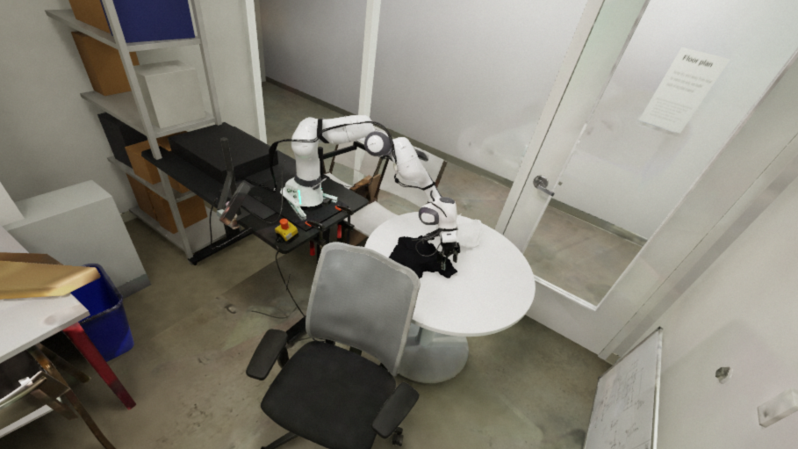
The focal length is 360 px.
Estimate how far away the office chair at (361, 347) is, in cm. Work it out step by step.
Physical size ≈ 81.1 cm
Opposite edges: (302, 436), (413, 270)
Size in the image = √((413 − 302)² + (436 − 270)²) = 200 px
Distance from the camera = focal length × physical size ÷ size in the image = 360 × 81.1 ÷ 200 = 146.0 cm
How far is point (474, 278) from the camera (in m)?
1.83
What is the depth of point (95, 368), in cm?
158.2
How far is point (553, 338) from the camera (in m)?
2.56
